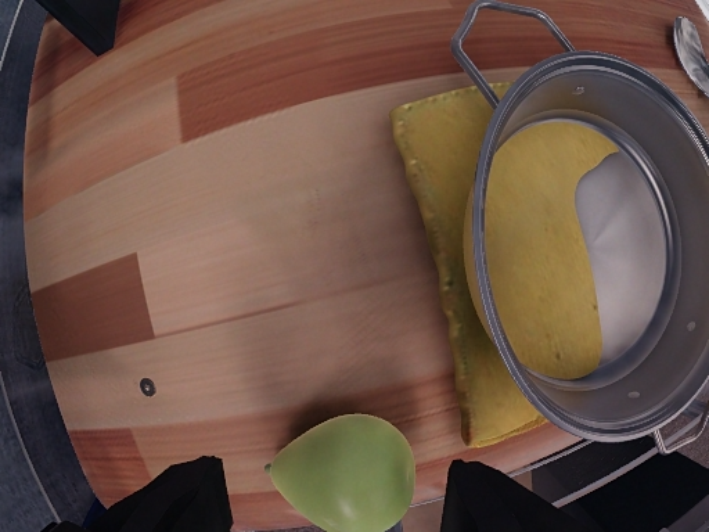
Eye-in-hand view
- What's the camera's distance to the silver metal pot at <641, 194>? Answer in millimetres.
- 92 mm from the camera.
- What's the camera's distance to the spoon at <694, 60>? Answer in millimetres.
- 96 mm from the camera.
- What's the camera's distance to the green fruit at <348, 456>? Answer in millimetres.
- 70 mm from the camera.
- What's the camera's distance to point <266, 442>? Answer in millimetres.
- 99 mm from the camera.
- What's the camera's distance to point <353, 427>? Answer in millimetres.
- 78 mm from the camera.
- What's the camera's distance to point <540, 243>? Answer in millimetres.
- 92 mm from the camera.
